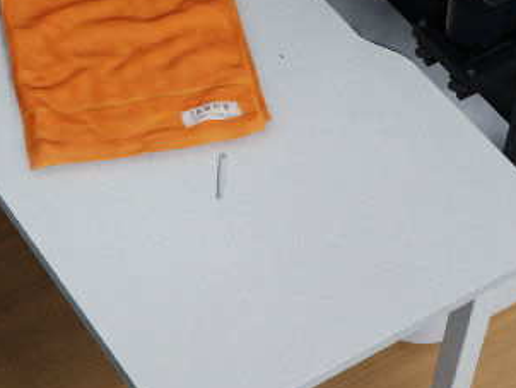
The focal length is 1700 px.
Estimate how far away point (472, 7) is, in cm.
221.0
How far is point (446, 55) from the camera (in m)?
2.282
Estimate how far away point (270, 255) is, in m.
2.153
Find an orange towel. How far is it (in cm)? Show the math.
Pixel: (173, 35)
Edge pixels: (12, 80), (247, 41)
Size in the image = sqrt((247 - 12)**2 + (80 - 41)**2) = 238 px
Real size ~ 33.4 cm
Distance from the camera = focal length * real size / size in the image = 1700 * 33.4 / 238 = 238.6 cm
